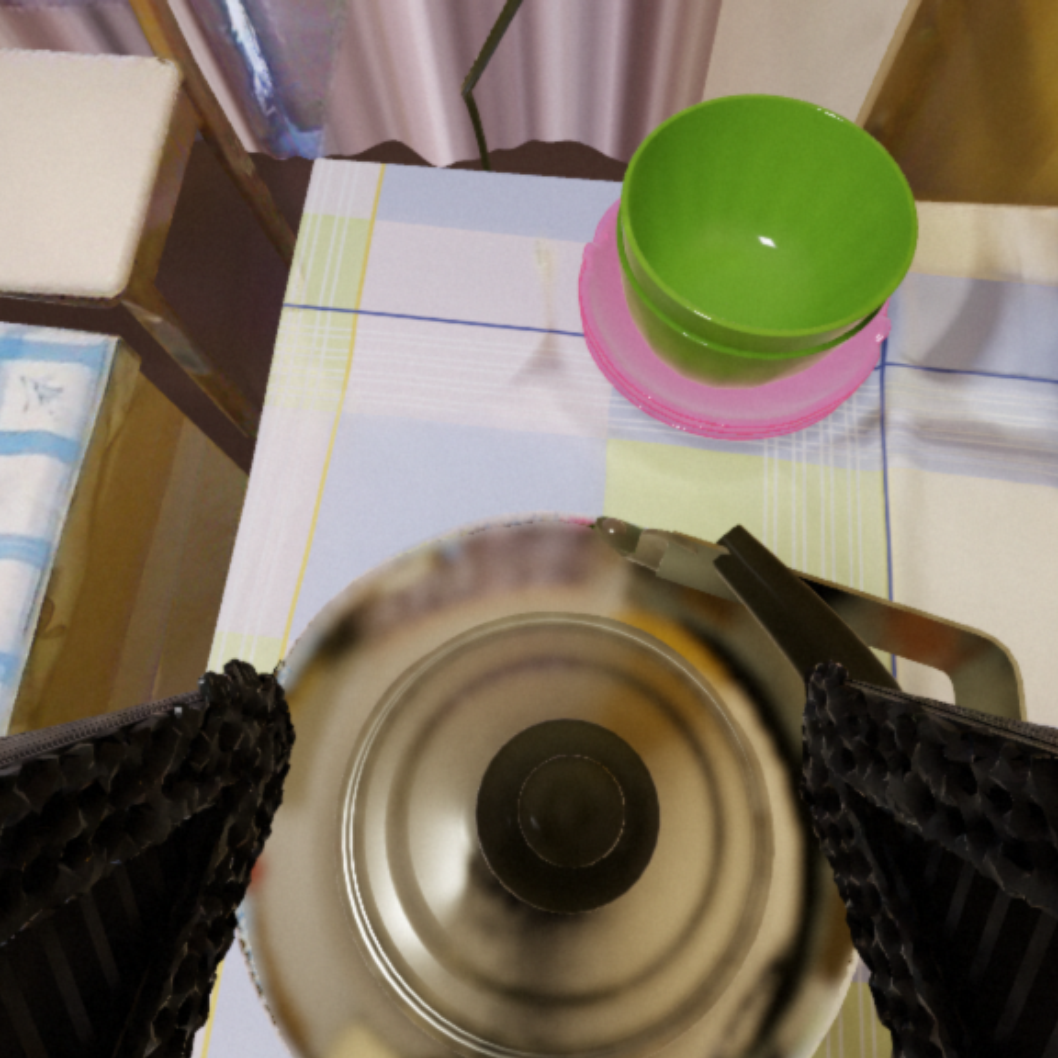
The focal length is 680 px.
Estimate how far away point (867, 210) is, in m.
0.369
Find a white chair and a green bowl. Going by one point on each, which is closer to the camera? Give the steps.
White chair: pixel (33, 153), depth ≈ 90.9 cm
Green bowl: pixel (798, 241), depth ≈ 40.6 cm
Compare the depths: 40.6 < 90.9
Closer: green bowl
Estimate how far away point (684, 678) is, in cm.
19.6
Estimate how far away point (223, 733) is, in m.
0.085
